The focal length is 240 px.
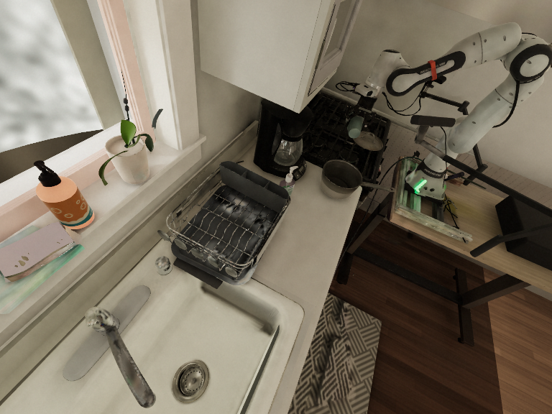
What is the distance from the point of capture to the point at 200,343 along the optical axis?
0.859 metres

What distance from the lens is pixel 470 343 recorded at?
167.7cm

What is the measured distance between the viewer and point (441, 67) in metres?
0.884

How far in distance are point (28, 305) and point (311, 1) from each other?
88.1 centimetres

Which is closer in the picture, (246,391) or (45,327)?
(45,327)

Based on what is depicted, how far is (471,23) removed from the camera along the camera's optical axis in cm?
129.2

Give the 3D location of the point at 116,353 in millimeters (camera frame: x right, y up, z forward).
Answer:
(-359, -331, 552)

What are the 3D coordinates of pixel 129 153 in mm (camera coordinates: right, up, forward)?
(-367, 133, 612)

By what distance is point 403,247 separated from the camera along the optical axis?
223.2 cm

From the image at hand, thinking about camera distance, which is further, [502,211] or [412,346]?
[412,346]

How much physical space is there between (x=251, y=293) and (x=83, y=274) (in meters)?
0.473

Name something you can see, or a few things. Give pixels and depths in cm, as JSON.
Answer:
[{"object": "faucet spout", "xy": [141, 397], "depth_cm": 48.5}, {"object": "silver lid", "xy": [374, 141], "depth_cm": 144.7}, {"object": "dish rack cutlery caddy", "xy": [276, 192], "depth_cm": 96.6}, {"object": "orange soap bottle", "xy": [51, 184], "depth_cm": 47.4}]

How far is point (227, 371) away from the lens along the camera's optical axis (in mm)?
823

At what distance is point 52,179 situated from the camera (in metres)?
0.470

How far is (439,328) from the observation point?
71.20 inches

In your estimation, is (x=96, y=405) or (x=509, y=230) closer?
(x=96, y=405)

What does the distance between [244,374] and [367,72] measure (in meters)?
1.845

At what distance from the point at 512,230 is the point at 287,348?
1.342 metres
